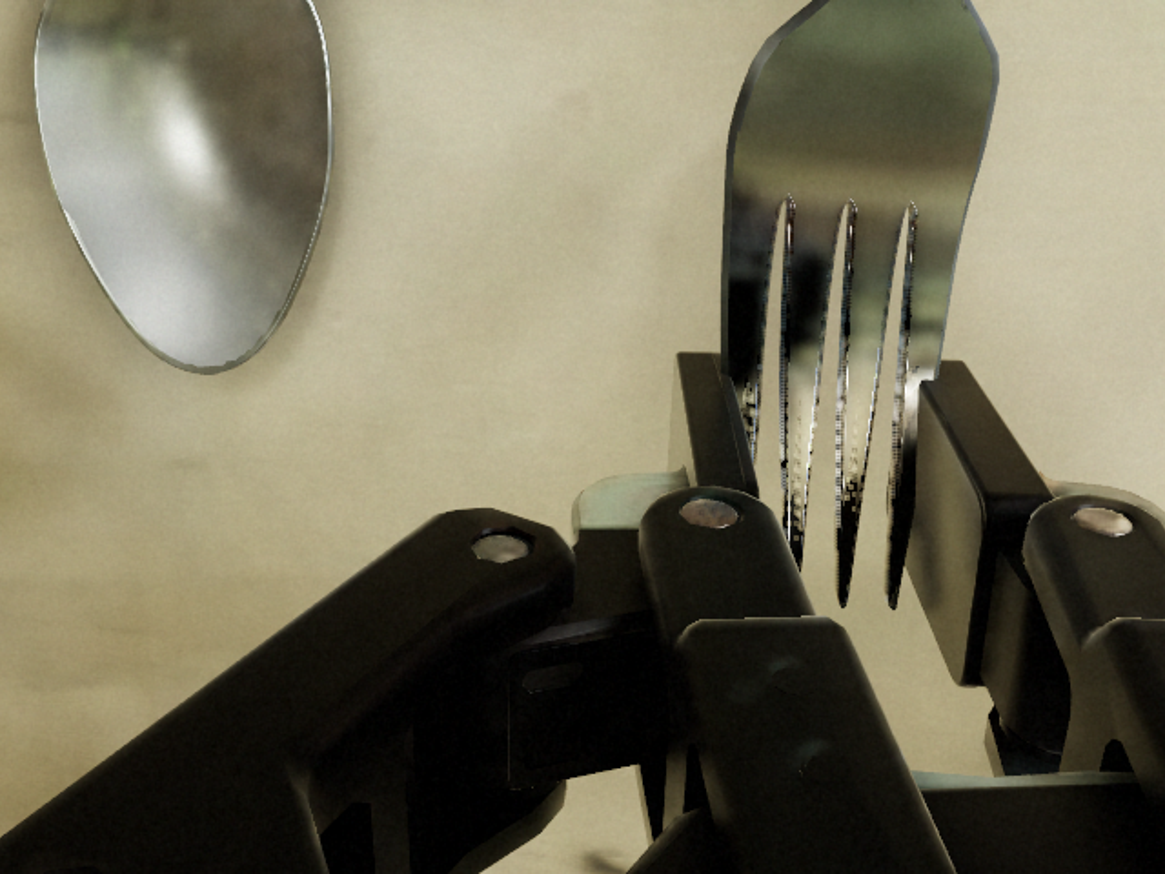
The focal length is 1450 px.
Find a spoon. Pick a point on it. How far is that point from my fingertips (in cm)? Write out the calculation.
Where the fingertips would meet: pixel (811, 427), depth ≈ 17.1 cm
Spoon: pixel (197, 142), depth ≈ 20.5 cm
Ahead = object depth - fingertip depth = 20.5 - 17.1 = 3.4 cm
Right of the fingertips ≈ -8.0 cm
Down from the fingertips ≈ -4.0 cm
Total distance = √(ahead² + right² + down²) = √(3.4² + (-8.0)² + (-4.0)²) = 9.6 cm
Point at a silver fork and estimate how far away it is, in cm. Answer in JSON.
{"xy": [818, 101], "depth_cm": 14.9}
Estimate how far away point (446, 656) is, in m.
0.109
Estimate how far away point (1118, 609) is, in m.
0.112
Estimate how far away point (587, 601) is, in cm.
12.2
